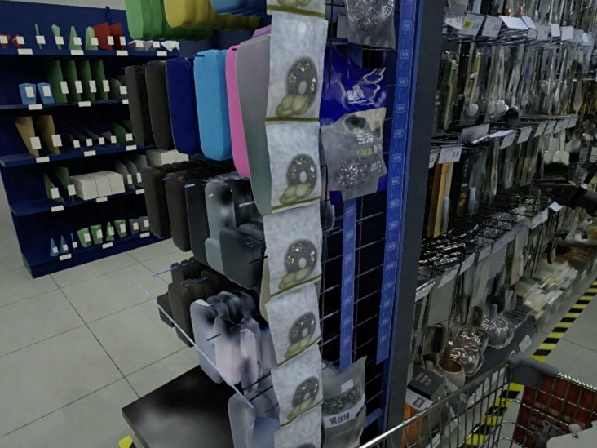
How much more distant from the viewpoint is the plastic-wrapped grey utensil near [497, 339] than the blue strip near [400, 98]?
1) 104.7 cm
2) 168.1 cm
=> 1
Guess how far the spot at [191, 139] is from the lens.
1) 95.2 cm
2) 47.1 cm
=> 1
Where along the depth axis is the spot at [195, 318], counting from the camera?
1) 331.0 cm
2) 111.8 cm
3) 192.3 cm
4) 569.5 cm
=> 2
